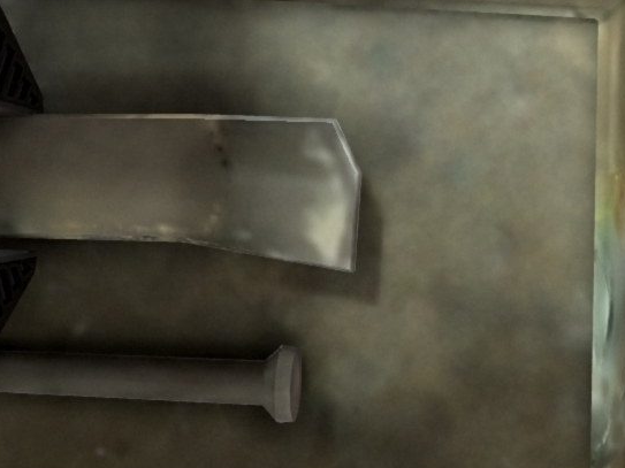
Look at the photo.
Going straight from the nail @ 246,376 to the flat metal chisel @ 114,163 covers 2.0 in.
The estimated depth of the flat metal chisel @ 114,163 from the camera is 7.8 in.
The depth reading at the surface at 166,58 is 8.7 in.
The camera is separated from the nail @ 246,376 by 8.3 in.
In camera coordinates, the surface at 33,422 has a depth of 9.0 in.
